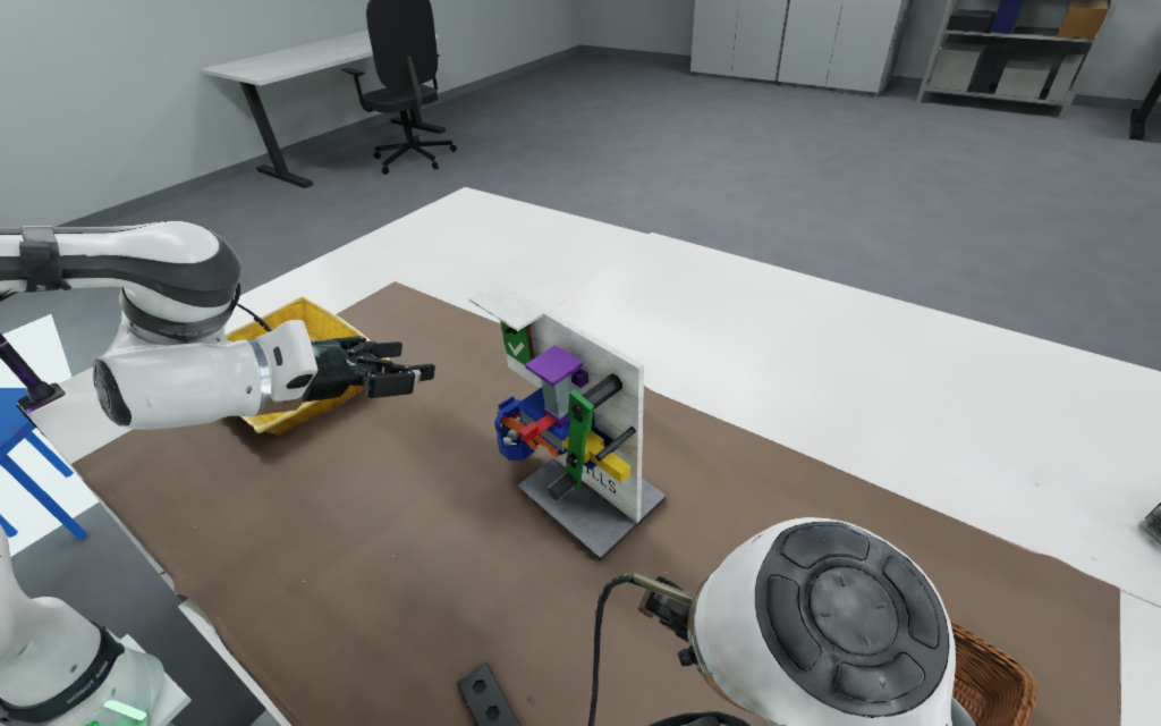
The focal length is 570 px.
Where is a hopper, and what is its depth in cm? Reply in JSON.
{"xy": [556, 368], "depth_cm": 75.9}
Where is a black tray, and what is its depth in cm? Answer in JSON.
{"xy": [483, 697], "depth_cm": 73.3}
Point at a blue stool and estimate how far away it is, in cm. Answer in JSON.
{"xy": [9, 412], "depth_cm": 172.3}
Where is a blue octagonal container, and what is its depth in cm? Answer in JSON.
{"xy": [511, 452], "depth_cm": 97.9}
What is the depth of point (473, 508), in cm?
97.1
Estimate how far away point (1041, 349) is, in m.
1.206
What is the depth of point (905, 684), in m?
0.198
